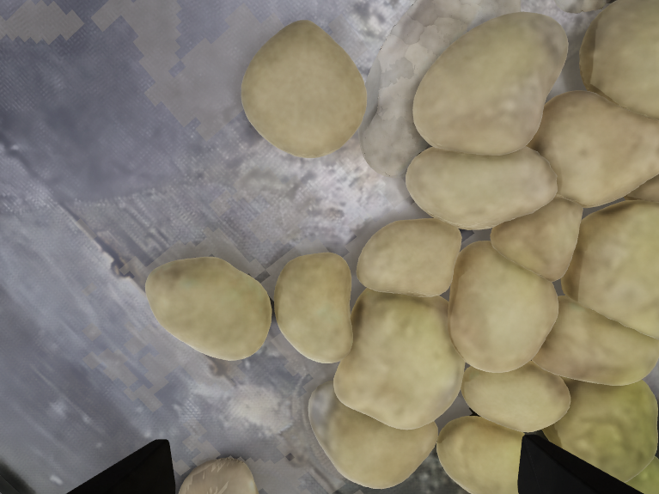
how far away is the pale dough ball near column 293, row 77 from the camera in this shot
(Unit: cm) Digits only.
25.7
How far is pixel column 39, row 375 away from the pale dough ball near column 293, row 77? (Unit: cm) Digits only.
25.9
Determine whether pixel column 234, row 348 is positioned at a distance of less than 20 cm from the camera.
no
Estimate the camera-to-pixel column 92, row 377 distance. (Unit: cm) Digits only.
34.8
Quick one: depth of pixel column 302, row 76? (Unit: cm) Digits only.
25.7
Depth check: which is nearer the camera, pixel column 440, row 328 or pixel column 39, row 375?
pixel column 440, row 328
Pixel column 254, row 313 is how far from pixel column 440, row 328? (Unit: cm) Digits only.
10.5
